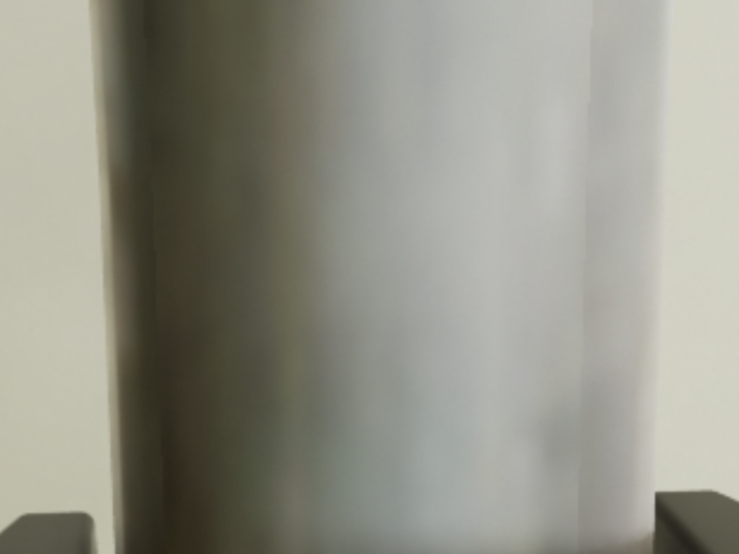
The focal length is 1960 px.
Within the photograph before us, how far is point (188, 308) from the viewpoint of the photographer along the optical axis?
8.9cm

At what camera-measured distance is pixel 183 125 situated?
86 millimetres

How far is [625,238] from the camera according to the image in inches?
3.56

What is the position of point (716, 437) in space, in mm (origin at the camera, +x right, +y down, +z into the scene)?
(46, 21, 272)

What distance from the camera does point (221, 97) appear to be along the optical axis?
0.276ft

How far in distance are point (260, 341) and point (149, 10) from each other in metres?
0.015

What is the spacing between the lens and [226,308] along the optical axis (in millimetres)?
88

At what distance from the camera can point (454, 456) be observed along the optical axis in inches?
3.51

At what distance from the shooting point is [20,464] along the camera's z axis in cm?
25.1

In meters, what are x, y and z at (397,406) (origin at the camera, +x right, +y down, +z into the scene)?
(0.001, 0.006, 0.088)

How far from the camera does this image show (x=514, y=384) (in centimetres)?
8.9

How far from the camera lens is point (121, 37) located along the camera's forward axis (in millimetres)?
87

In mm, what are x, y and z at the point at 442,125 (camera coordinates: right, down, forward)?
(3, -6, 84)

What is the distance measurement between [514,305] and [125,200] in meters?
0.018

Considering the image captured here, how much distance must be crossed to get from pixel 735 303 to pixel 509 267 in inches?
7.28
